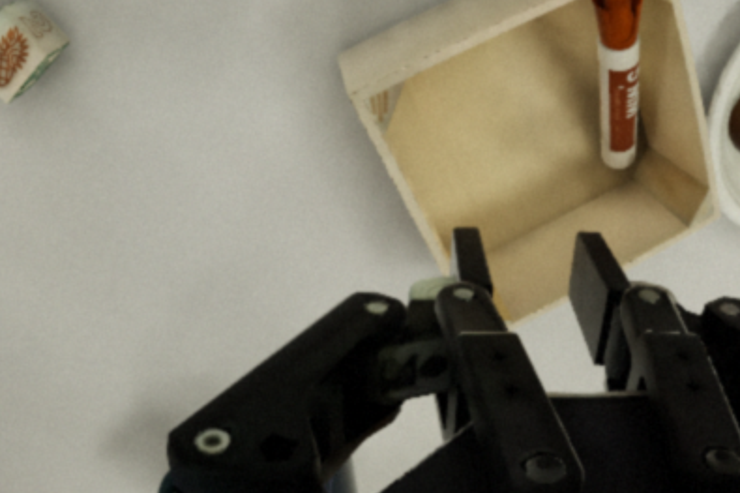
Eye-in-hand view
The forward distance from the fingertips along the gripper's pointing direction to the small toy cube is 0.049 m.
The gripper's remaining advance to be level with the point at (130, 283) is 0.096 m.
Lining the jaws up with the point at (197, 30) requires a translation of 0.128 m to the left and 0.063 m up.
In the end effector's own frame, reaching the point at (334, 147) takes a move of 0.072 m to the left, 0.004 m up and 0.112 m forward.
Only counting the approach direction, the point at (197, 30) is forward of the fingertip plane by 0.093 m.
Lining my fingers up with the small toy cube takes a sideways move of 0.190 m to the left.
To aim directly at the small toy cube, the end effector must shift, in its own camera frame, up.
